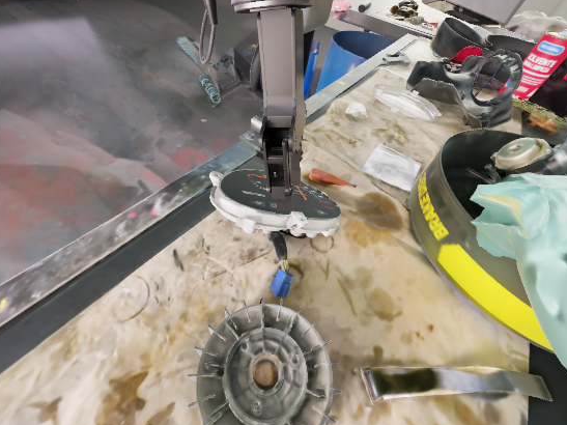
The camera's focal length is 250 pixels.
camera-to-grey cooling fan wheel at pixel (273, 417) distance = 0.228 m.
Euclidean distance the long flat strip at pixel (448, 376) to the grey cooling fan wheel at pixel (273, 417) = 0.212 m.
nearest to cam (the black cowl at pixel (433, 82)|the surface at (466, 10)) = The surface at (466, 10).
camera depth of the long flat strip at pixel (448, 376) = 0.302 m.
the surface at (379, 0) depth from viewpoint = 1.510 m.
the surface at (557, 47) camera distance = 0.713 m.
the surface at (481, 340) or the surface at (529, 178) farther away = The surface at (481, 340).
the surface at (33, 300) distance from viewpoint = 0.272 m.
